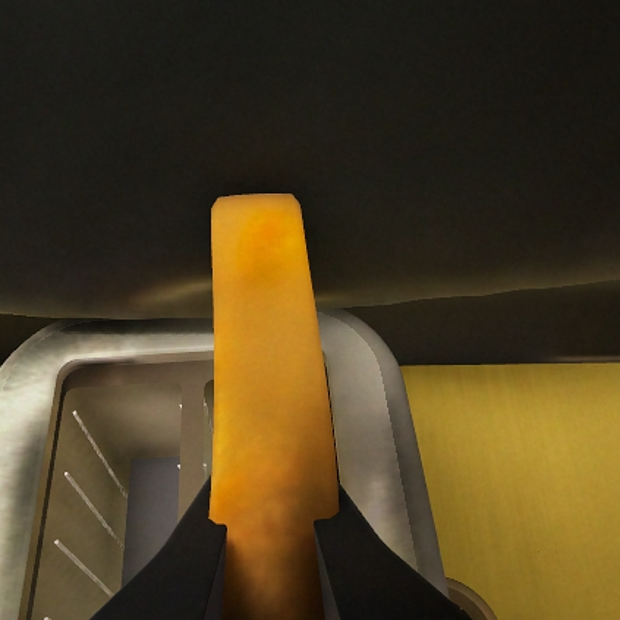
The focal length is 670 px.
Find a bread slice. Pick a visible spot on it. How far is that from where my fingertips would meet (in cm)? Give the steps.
Where the fingertips would meet: at (271, 483), depth ≈ 11.5 cm
Bread slice: at (290, 474), depth ≈ 8.9 cm
Ahead = object depth − fingertip depth = 8.9 − 11.5 = -2.6 cm
Right of the fingertips ≈ 0.3 cm
Down from the fingertips ≈ -1.0 cm
Total distance = √(ahead² + right² + down²) = √((-2.6)² + 0.3² + (-1.0)²) = 2.8 cm
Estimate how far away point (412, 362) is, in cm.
38.2
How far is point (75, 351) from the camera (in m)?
0.20
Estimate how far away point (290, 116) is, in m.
0.12
